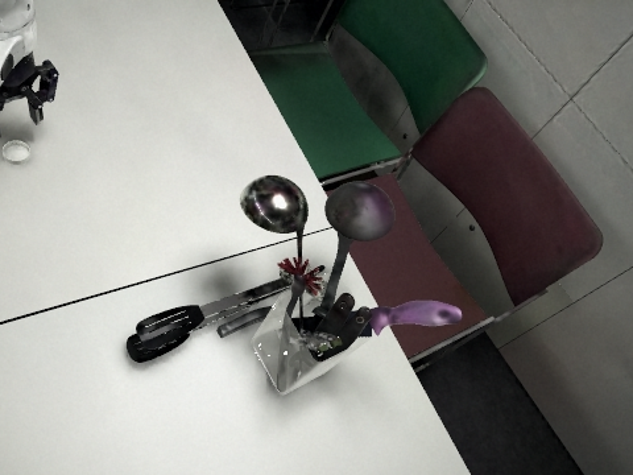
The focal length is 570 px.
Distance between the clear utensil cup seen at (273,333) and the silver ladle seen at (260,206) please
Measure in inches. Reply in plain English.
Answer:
Approximately 7.7 in.
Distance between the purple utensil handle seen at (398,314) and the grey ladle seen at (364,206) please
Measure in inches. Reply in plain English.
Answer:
Approximately 5.6 in.
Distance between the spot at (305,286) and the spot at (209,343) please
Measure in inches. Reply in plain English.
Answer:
Approximately 8.4 in.
